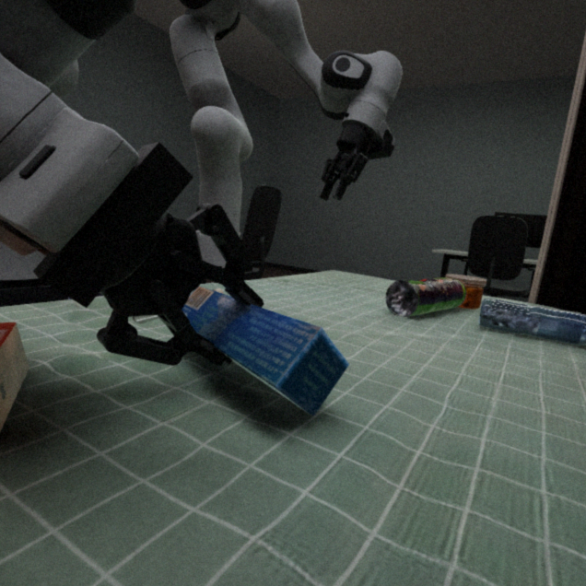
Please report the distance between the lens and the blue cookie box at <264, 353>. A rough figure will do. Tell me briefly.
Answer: Roughly 29 centimetres.
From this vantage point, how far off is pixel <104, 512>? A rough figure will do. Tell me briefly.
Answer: Roughly 19 centimetres from the viewpoint.
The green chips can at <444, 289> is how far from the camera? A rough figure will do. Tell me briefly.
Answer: The camera is 76 centimetres from the green chips can at <444, 289>.
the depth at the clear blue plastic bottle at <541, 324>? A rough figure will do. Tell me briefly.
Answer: 63 centimetres or so.
